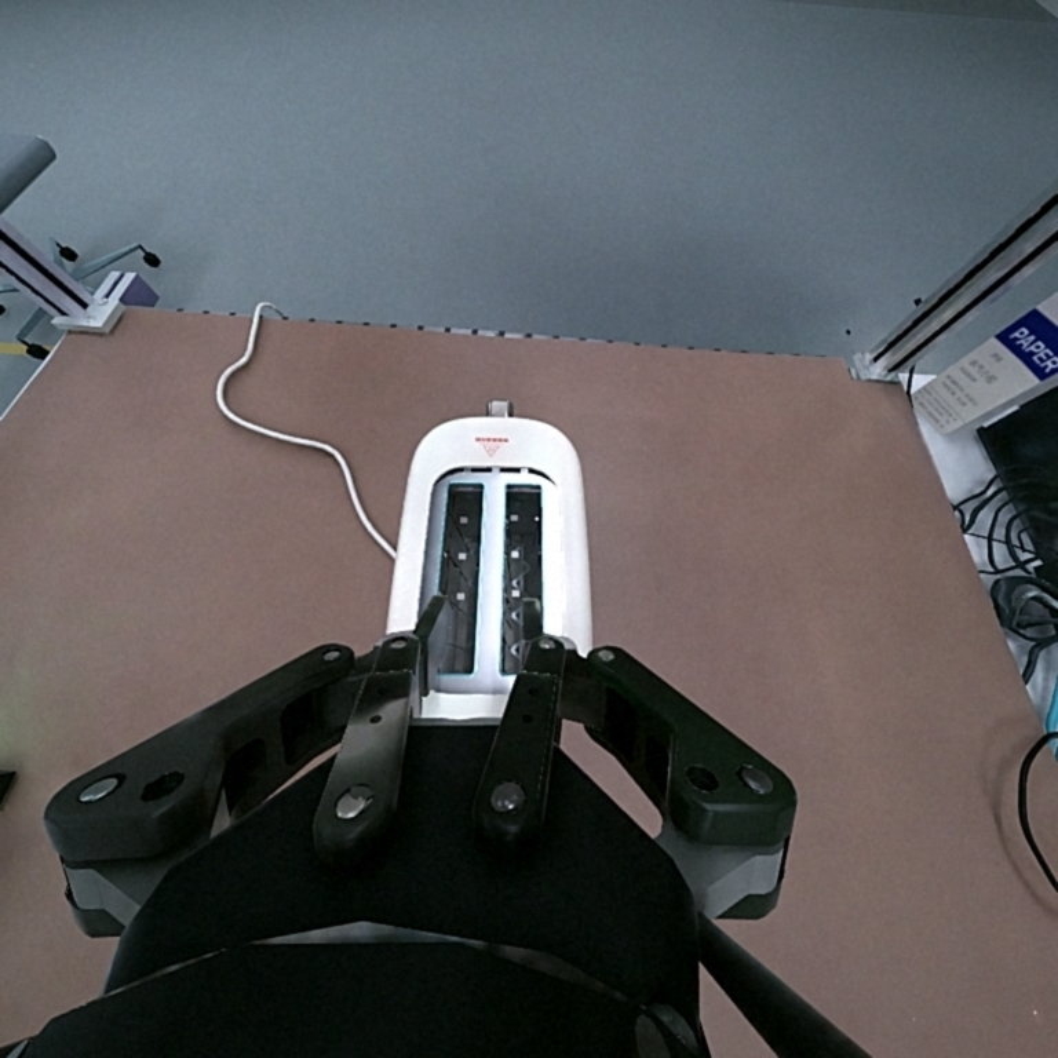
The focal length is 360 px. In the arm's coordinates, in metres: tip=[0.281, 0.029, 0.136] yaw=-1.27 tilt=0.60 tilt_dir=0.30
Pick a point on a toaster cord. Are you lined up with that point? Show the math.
Toaster cord: at (350, 481)
Spot straight below the gripper: (496, 634)
Gap right in the image ≈ -0.181 m
Gap up in the image ≈ 0.189 m
Image right, in the arm's axes = (cos(yaw), sin(yaw)) = (cos(-1.27), sin(-1.27)) = (0.296, -0.955)
Image up, in the arm's axes = (-sin(yaw), cos(yaw)) = (0.955, 0.296)
Move = gap right × image right + gap up × image up = -0.181 × (0.296, -0.955) + 0.189 × (0.955, 0.296) = (0.127, 0.229) m
Target = tip + move = (0.281, 0.029) + (0.127, 0.229) = (0.408, 0.258) m
Distance to move = √(0.127² + 0.229²) = 0.262 m
Lined up (within 0.02 m)? 0.262 ≥ 0.02, so no
